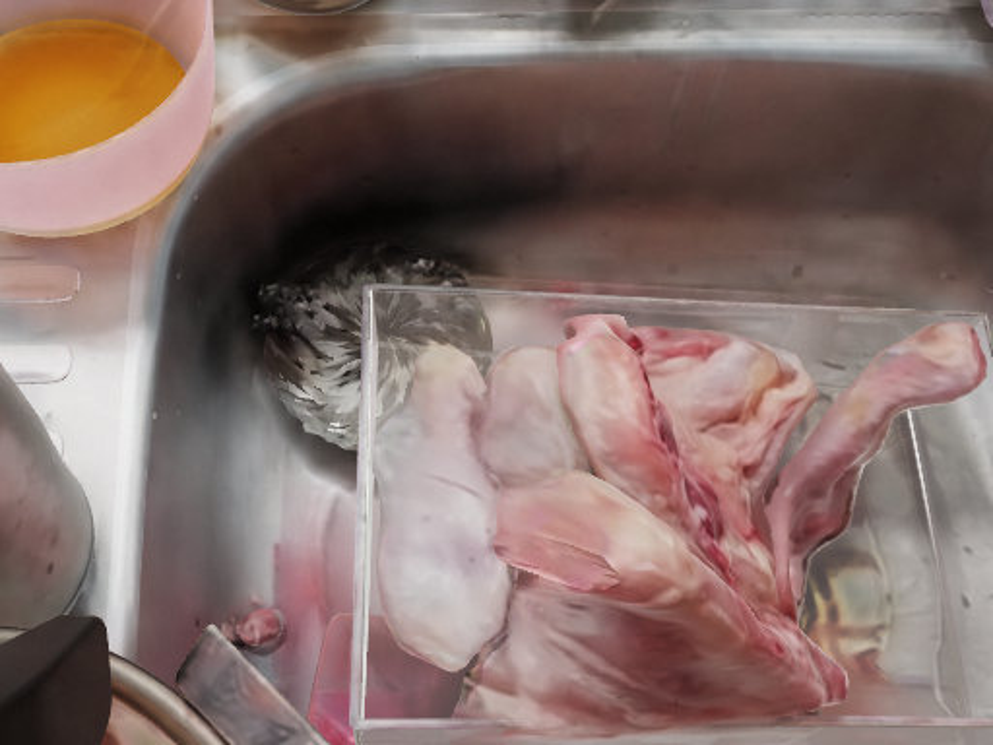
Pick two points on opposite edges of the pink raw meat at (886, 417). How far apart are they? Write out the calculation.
True span: about 12.5 cm
Edge pixels: (775, 565), (959, 322)
Apparent span = sqrt((959 - 775)^2 + (565 - 322)^2) = 305 px
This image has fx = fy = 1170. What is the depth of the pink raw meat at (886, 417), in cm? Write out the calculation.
Distance = focal length * true span / apparent span = 1170 * 12.5 / 305 = 48.0 cm
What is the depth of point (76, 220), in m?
0.394
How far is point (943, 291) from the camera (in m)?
0.581
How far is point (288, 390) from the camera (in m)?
0.505
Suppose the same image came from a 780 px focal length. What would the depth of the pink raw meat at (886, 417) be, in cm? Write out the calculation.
Distance = focal length * true span / apparent span = 780 * 12.5 / 305 = 32.0 cm
